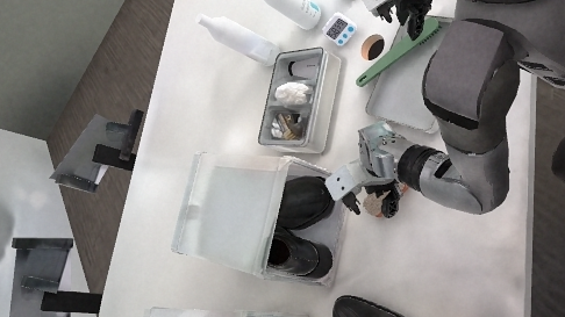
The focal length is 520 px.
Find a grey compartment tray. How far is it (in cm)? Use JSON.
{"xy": [317, 109], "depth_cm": 107.5}
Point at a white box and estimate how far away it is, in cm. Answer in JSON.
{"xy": [237, 187], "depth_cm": 97.0}
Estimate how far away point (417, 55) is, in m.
0.99
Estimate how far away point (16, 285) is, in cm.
156.9
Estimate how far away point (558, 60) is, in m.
0.49
